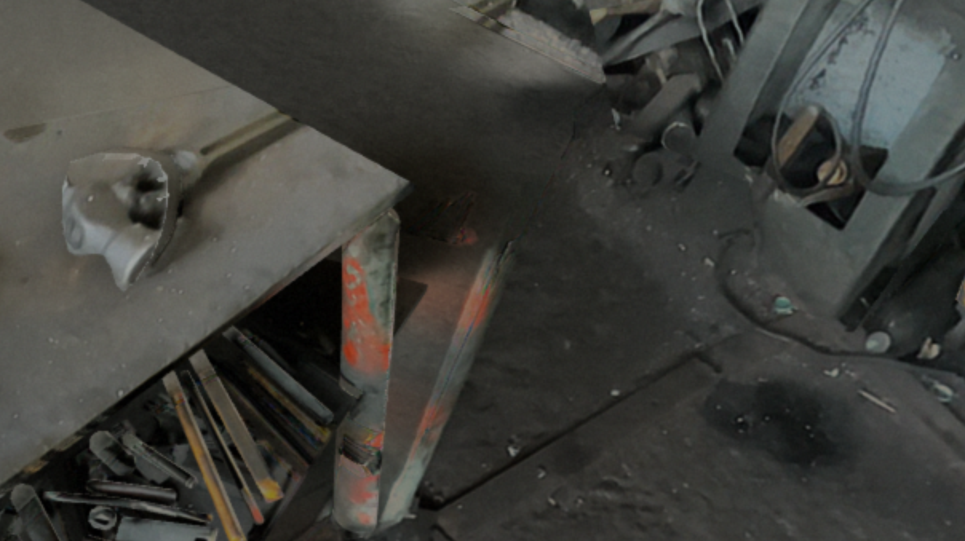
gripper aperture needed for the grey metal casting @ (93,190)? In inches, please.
About 3.2 inches.
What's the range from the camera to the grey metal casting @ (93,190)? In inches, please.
Around 37.5 inches.
